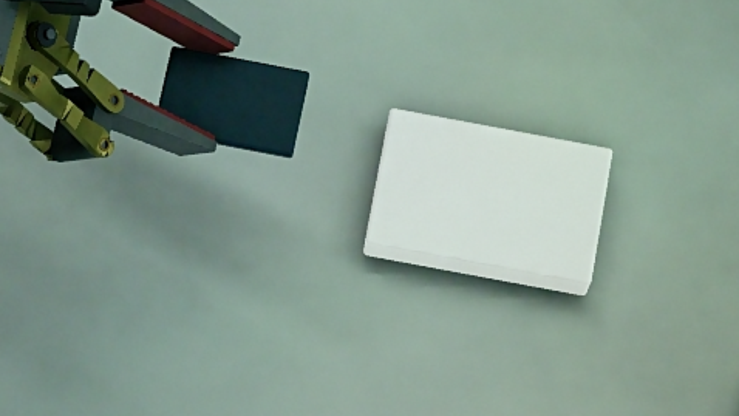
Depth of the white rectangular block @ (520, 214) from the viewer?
134 cm
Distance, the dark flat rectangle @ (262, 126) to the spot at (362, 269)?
11 cm
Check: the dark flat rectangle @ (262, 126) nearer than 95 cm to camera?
no
